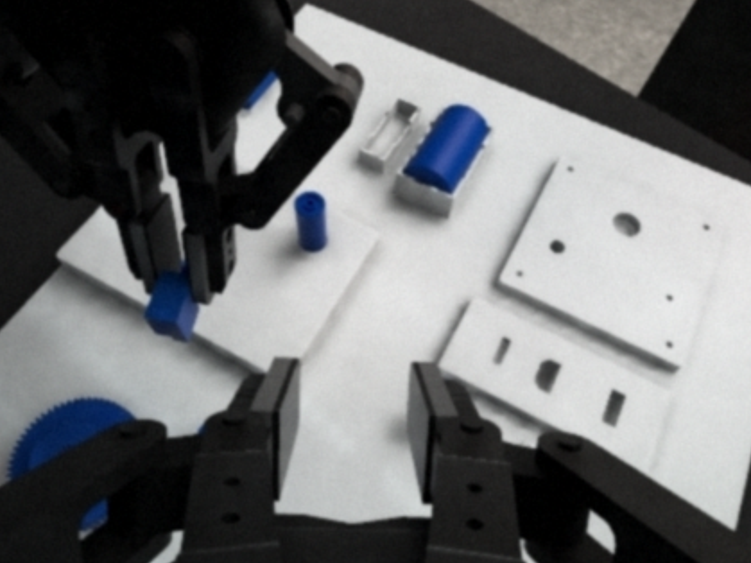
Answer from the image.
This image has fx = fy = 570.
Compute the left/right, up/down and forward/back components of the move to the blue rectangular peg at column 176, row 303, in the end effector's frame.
0.068 m to the left, 0.011 m up, 0.065 m forward
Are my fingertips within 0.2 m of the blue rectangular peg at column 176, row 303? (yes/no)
Yes
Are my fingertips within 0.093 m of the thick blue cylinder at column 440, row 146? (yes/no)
No
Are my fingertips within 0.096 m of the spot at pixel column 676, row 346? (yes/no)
No
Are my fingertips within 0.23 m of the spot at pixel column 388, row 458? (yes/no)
Yes
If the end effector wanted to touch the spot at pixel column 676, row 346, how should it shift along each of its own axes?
0.178 m to the right, 0.039 m down, 0.151 m forward
